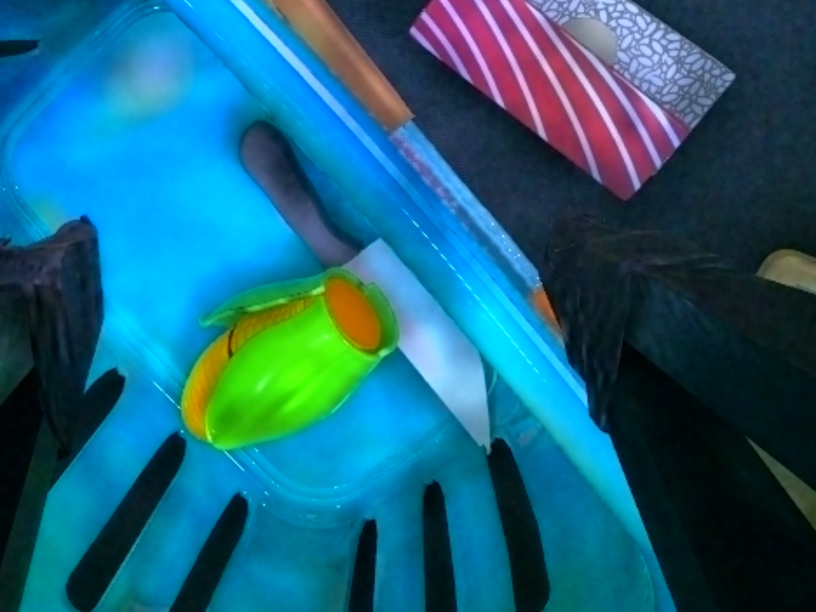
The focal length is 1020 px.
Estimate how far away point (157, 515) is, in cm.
33.2
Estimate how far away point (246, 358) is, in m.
0.303
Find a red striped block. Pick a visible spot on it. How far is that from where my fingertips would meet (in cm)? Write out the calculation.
Where the fingertips would meet: at (320, 235), depth ≈ 14.7 cm
Red striped block: at (590, 96), depth ≈ 27.1 cm
Ahead = object depth − fingertip depth = 27.1 − 14.7 = 12.4 cm
Right of the fingertips ≈ 7.3 cm
Down from the fingertips ≈ -4.0 cm
Straight-line distance = √(ahead² + right² + down²) = √(12.4² + 7.3² + (-4.0)²) = 14.9 cm
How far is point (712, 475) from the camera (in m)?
0.116
